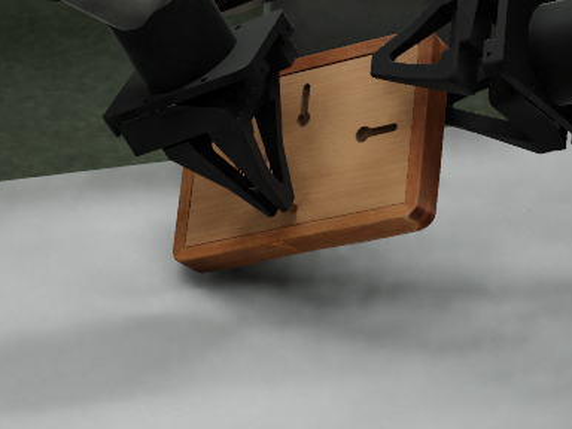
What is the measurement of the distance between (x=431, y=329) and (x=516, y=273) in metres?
0.08

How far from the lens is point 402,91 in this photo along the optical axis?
1442 millimetres

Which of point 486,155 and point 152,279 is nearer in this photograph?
point 152,279

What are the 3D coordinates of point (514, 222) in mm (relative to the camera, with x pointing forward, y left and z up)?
(1551, -140, -5)

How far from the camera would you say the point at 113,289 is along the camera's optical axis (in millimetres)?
1486

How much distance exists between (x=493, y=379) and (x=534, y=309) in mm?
80

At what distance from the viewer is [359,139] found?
4.764ft

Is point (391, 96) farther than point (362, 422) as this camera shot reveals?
Yes

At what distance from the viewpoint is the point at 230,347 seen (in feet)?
4.68

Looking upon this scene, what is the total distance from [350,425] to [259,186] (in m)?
0.15

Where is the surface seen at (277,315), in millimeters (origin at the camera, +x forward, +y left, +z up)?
(1458, 5, -58)

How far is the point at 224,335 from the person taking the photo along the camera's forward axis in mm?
1438

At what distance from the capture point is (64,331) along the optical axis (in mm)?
1445

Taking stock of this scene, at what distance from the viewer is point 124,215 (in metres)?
1.57

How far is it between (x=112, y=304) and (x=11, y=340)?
67mm

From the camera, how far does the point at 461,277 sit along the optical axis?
4.896ft

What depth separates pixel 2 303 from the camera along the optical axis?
58.04 inches

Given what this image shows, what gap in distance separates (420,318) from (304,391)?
101 millimetres

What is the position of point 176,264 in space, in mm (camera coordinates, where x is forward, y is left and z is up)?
(1511, 65, -30)

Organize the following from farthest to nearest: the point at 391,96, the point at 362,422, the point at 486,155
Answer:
1. the point at 486,155
2. the point at 391,96
3. the point at 362,422

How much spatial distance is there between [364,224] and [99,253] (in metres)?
0.19

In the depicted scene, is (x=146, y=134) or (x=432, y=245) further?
(x=432, y=245)

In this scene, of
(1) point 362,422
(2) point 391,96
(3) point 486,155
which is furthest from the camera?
(3) point 486,155
